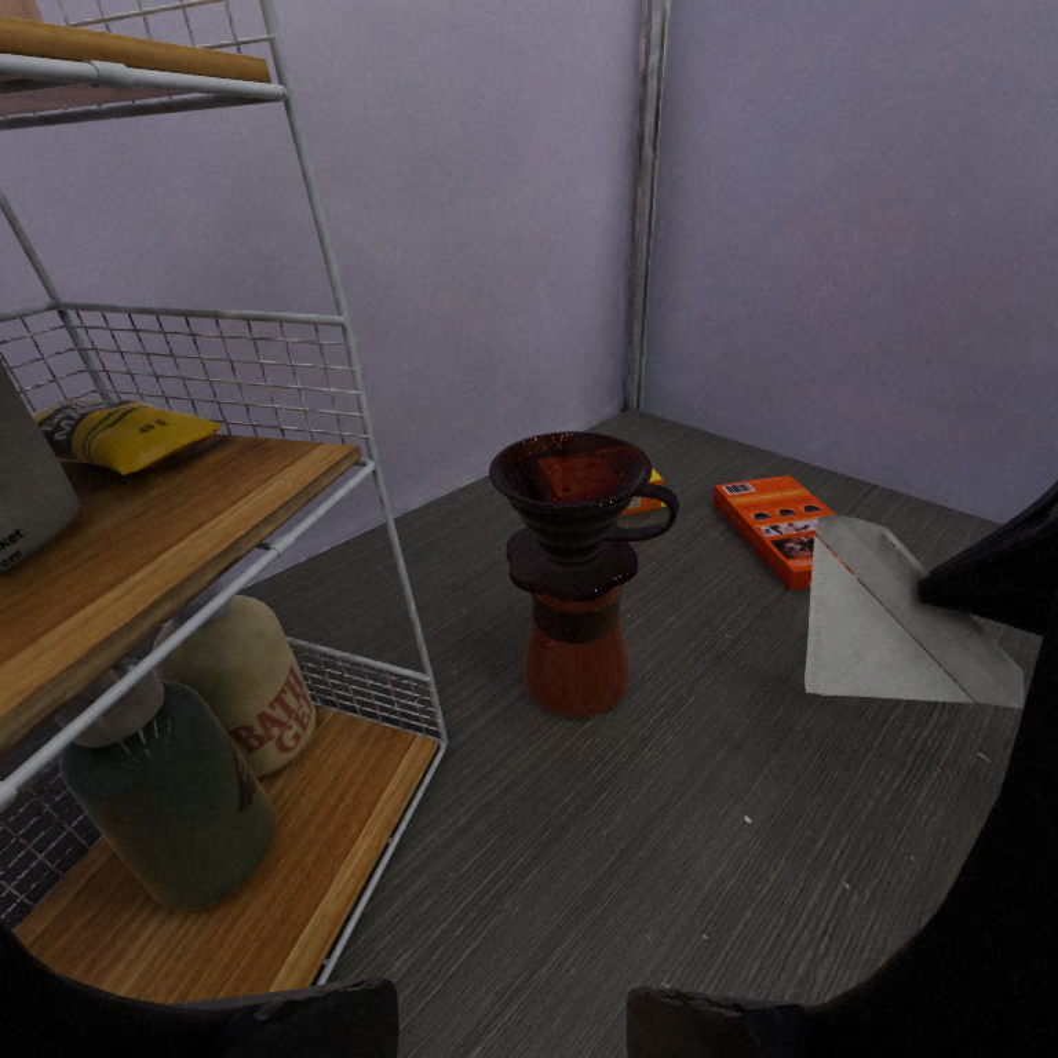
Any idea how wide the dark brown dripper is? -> I'd estimate 9.7 centimeters.
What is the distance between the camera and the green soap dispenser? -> That's 27.4 centimeters.
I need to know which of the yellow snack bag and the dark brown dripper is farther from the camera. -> The dark brown dripper lies farther out.
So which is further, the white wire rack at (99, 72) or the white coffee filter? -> Looks like the white coffee filter.
